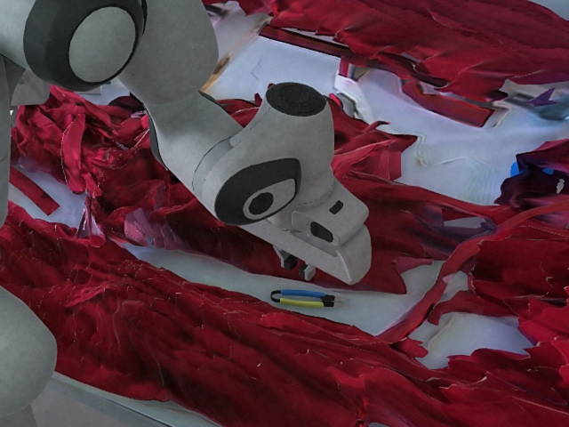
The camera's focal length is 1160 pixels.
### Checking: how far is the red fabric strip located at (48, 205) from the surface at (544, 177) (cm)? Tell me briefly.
Around 73 cm.

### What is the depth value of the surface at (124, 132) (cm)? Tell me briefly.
Looks like 175 cm.

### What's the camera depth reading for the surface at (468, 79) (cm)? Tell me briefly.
Somewhere near 188 cm.

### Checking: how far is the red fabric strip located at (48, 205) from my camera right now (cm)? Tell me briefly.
Maybe 172 cm.

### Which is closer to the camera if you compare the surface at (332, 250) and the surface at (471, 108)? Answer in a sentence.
The surface at (332, 250) is closest.

